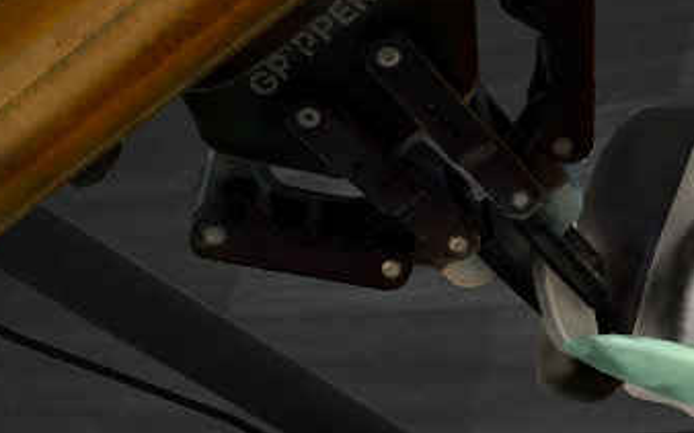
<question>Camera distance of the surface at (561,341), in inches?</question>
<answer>16.8 in</answer>
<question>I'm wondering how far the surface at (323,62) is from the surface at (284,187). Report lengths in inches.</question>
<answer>2.2 in</answer>
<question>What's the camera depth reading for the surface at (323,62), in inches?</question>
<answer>16.3 in</answer>
